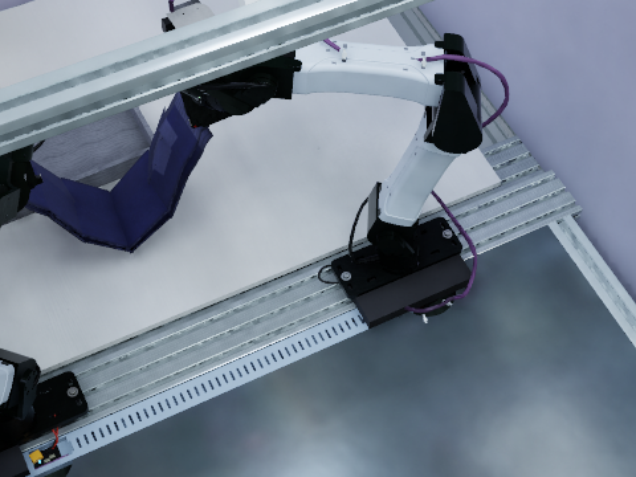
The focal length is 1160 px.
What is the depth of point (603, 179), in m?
1.763
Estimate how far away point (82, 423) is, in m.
1.626
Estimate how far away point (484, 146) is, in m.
1.960
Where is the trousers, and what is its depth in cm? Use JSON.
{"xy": [90, 210], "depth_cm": 173.1}
